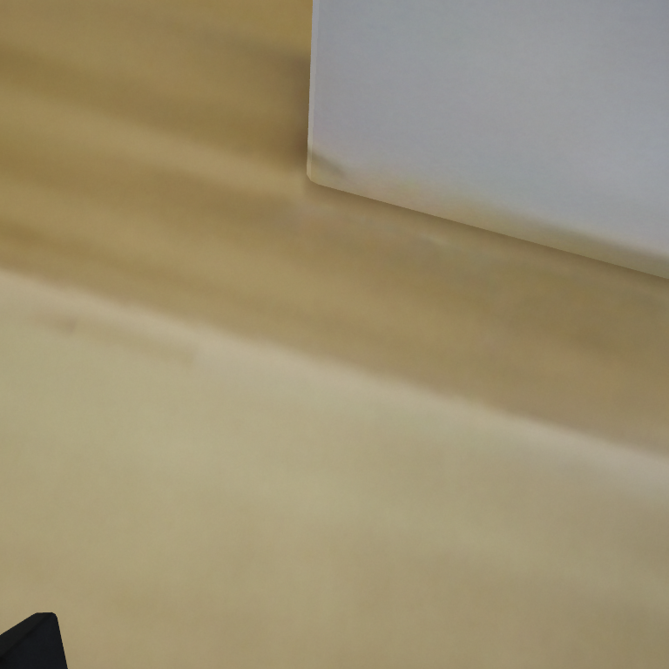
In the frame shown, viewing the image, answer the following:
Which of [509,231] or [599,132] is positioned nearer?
[599,132]

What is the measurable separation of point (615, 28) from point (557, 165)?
4.6 centimetres

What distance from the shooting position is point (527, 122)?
5.60 inches

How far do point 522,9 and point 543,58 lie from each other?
0.01 m

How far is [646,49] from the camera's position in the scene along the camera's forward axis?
4.48 inches

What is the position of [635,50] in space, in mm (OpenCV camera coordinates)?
(45, -43, 115)

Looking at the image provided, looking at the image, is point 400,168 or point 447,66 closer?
point 447,66

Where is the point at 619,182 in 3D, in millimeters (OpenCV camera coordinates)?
(58, -31, 155)

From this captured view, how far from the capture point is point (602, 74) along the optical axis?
0.402 ft

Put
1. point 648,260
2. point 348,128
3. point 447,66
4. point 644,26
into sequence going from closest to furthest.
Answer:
point 644,26, point 447,66, point 348,128, point 648,260

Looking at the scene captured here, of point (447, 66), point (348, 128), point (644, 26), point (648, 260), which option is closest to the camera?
point (644, 26)

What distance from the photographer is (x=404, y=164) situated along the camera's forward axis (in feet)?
0.57

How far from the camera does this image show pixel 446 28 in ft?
0.40

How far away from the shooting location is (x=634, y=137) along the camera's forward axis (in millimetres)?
138

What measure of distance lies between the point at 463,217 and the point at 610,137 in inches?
2.26

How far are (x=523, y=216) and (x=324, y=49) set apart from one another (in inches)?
2.77

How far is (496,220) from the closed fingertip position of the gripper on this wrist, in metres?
0.11

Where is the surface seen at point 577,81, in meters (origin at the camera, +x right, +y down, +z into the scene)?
(0.040, -0.042, 0.126)

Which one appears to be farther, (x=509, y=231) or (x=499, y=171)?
(x=509, y=231)

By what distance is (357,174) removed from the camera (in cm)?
18.6

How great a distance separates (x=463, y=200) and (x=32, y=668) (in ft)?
0.44

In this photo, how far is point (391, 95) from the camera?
0.478 feet

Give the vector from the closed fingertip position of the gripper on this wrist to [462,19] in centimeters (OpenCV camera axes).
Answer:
(1.5, -9.2, 0.7)

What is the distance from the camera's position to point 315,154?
18.1 centimetres

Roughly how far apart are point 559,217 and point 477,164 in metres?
0.03
